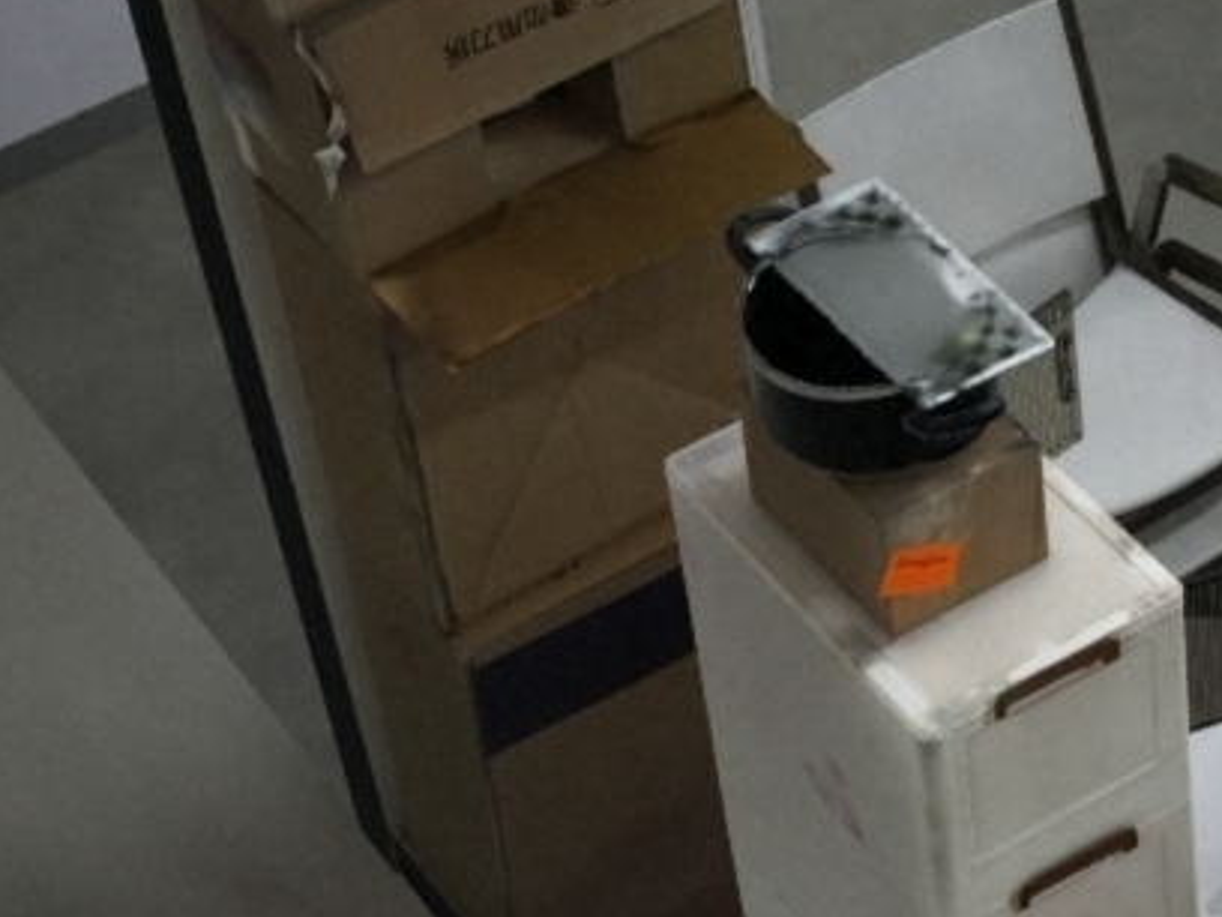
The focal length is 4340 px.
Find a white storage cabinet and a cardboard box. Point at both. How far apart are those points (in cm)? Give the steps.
White storage cabinet: pixel (971, 810), depth: about 408.6 cm
Cardboard box: pixel (953, 510), depth: about 397.7 cm
Offset across the image: about 27.2 cm
Depth offset = 408.6 - 397.7 = 10.9 cm
Total distance = sqrt(offset across the image^2 + depth offset^2) = sqrt(27.2^2 + 10.9^2) = 29.3 cm
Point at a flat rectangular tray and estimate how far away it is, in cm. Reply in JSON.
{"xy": [882, 298], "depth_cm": 395.8}
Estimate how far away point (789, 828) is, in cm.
444.7
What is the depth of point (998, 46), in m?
5.698
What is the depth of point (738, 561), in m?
4.183
